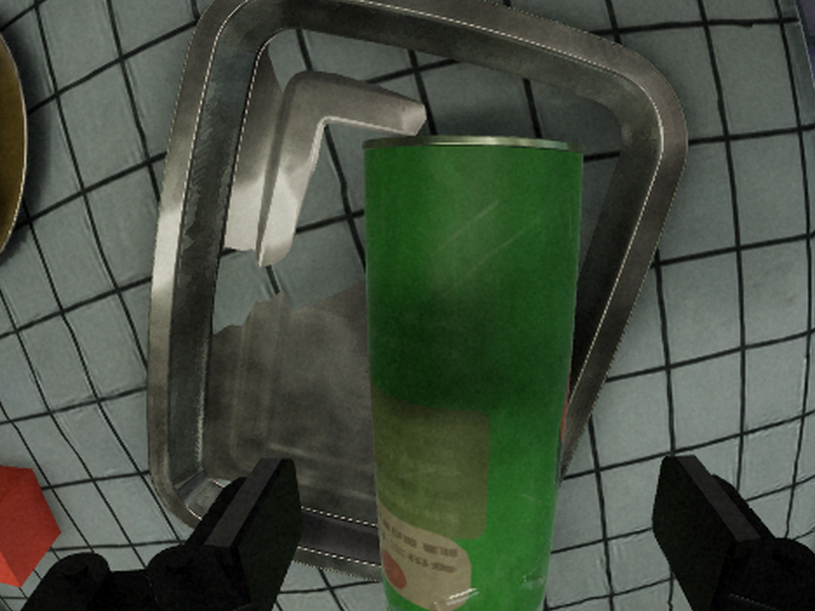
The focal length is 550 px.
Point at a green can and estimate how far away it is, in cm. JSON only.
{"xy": [453, 310], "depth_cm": 14.5}
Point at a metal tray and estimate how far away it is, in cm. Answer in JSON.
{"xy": [215, 408], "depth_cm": 23.5}
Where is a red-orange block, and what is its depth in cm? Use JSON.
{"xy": [7, 503], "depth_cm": 22.7}
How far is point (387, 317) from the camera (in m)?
0.156
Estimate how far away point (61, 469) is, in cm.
25.3
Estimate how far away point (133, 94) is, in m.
0.182
